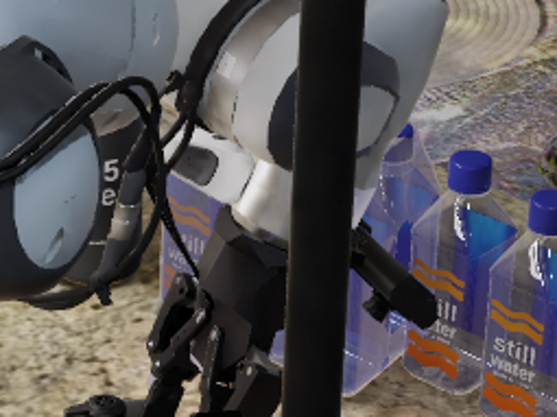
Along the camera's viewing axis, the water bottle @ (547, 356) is 176cm out.
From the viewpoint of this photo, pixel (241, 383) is 155cm away.
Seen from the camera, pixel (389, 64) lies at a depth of 149cm.
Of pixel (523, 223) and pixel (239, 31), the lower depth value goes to pixel (239, 31).
